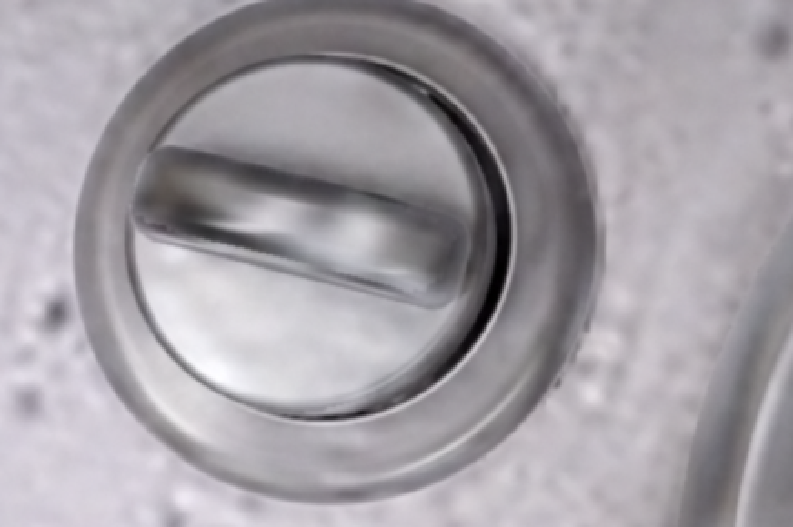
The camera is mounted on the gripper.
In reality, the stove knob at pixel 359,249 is 36 millimeters wide.
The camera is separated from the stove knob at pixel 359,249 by 130 millimeters.
